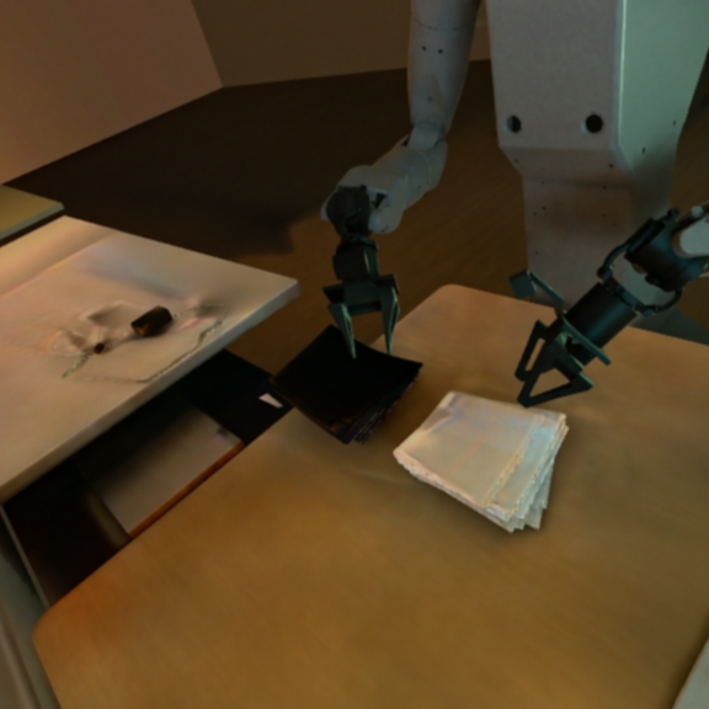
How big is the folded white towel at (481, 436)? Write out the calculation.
Real span ≈ 15.9 cm
Opposite edges: (434, 409), (537, 469)
Apparent span = √((537 − 434)² + (469 − 409)²) = 119 px
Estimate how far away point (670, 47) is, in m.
0.73
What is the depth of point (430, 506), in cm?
68.0
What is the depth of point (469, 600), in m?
0.57
